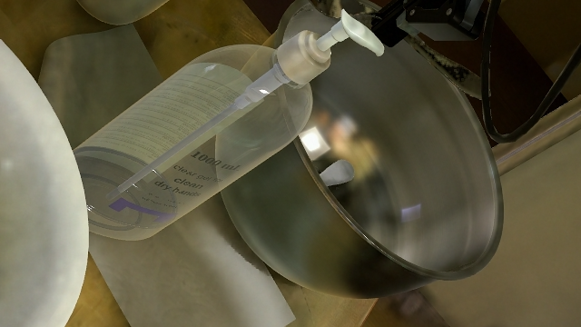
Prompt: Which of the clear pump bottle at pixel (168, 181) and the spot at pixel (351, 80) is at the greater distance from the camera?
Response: spot at pixel (351, 80)

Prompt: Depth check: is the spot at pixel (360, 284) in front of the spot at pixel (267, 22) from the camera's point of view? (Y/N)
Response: Y

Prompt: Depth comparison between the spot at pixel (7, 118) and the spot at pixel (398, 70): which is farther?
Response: spot at pixel (398, 70)

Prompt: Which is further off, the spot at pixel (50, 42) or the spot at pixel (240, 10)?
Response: spot at pixel (240, 10)

